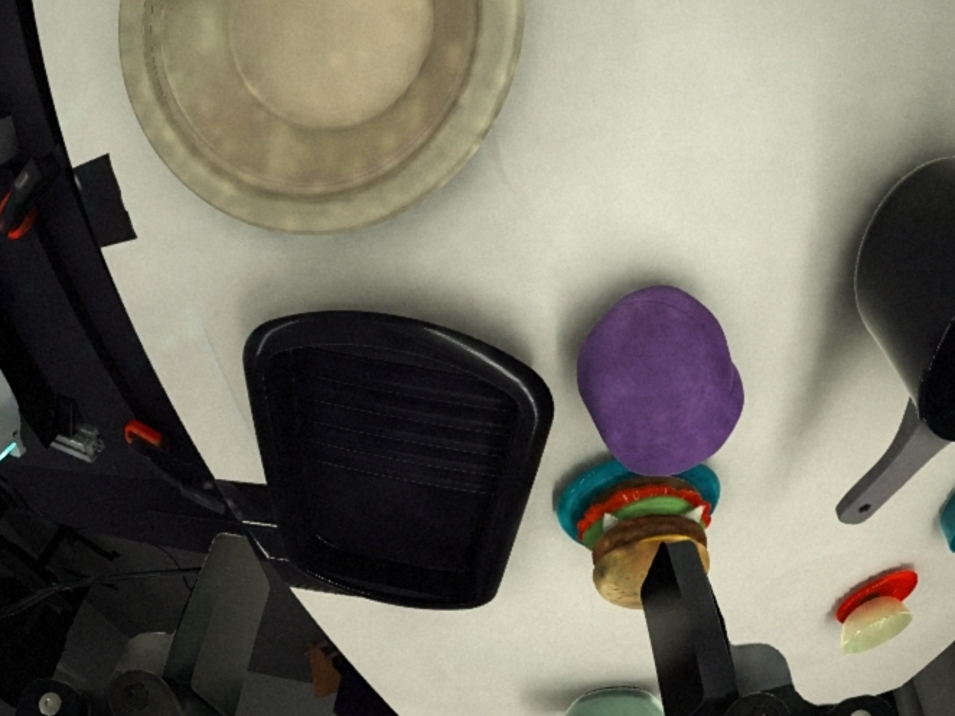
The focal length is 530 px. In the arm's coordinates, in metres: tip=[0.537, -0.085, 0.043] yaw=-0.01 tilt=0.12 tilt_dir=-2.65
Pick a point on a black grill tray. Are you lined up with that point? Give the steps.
Black grill tray: at (372, 423)
Going straight down, the gripper lands at: (496, 262)
Error right in the picture ~ -0.067 m
Error up in the picture ~ -0.102 m
Picture right, in the arm's axes = (cos(yaw), sin(yaw)) = (cos(-0.01), sin(-0.01)) = (1.000, -0.010)
Picture up, in the arm's axes = (-sin(yaw), cos(yaw)) = (0.010, 1.000)
Move = error right * picture right + error up * picture up = -0.067 * (1.000, -0.010) + (-0.102) * (0.010, 1.000) = (-0.068, -0.101) m
New position = tip + move = (0.537, -0.085) + (-0.068, -0.101) = (0.469, -0.186) m
Length of the move = sqrt((-0.068)**2 + (-0.101)**2) = 0.122 m
Lined up (within 0.02 m)? 0.122 >= 0.02, so no
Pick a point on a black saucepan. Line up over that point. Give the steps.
Black saucepan: at (928, 308)
Going straight down, the gripper lands at: (496, 262)
Error right in the picture ~ 0.167 m
Error up in the picture ~ 0.027 m, after correcting for the viewing angle (in raw pixels, the point is below the landing spot)
Picture right, in the arm's axes = (cos(yaw), sin(yaw)) = (cos(-0.01), sin(-0.01)) = (1.000, -0.010)
Picture up, in the arm's axes = (-sin(yaw), cos(yaw)) = (0.010, 1.000)
Move = error right * picture right + error up * picture up = 0.167 * (1.000, -0.010) + 0.027 * (0.010, 1.000) = (0.167, 0.025) m
New position = tip + move = (0.537, -0.085) + (0.167, 0.025) = (0.704, -0.060) m
Length of the move = sqrt(0.167**2 + 0.025**2) = 0.169 m
Lined up to begin with (within 0.02 m)? 0.169 >= 0.02, so no
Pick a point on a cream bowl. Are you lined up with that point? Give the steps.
Cream bowl: at (367, 41)
Going straight down, the gripper lands at: (496, 262)
Error right in the picture ~ -0.052 m
Error up in the picture ~ 0.096 m
Picture right, in the arm's axes = (cos(yaw), sin(yaw)) = (cos(-0.01), sin(-0.01)) = (1.000, -0.010)
Picture up, in the arm's axes = (-sin(yaw), cos(yaw)) = (0.010, 1.000)
Move = error right * picture right + error up * picture up = -0.052 * (1.000, -0.010) + 0.096 * (0.010, 1.000) = (-0.051, 0.097) m
New position = tip + move = (0.537, -0.085) + (-0.051, 0.097) = (0.486, 0.012) m
Length of the move = sqrt((-0.051)**2 + 0.097**2) = 0.110 m
Lined up (within 0.02 m)? 0.110 >= 0.02, so no
